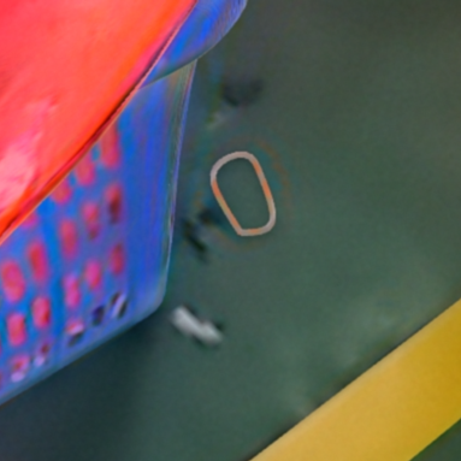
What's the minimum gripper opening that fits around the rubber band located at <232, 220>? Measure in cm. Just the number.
3.2

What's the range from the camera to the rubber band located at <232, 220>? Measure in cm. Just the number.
58.8

